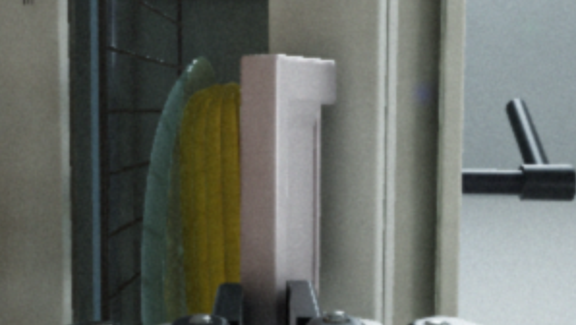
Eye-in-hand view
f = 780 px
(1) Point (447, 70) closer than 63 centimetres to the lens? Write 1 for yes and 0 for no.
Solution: 1
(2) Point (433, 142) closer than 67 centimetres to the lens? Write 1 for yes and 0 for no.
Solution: 1
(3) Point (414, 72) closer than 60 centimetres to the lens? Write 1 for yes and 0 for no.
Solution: 1
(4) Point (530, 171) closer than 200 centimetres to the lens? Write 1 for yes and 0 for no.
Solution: 1
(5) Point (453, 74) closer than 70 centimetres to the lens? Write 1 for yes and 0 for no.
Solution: 1
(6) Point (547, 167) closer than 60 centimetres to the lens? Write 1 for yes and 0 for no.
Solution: 0
